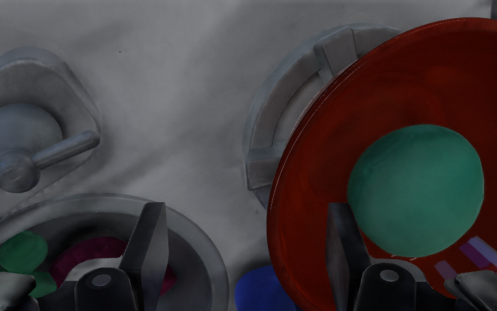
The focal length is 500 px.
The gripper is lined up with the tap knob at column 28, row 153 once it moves 8.1 cm left and 1.2 cm up.
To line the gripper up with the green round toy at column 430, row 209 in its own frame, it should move 8.3 cm right and 2.6 cm down.
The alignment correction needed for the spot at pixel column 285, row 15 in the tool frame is 1.9 cm right and 5.0 cm up.
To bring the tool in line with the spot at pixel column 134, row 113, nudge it left.
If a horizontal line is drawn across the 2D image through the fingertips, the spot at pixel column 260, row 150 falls above it.
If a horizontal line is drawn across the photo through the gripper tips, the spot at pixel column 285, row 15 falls above it.
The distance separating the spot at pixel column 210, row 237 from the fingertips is 14.0 cm.
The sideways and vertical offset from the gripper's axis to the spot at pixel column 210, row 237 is 2.2 cm left and 7.6 cm down.
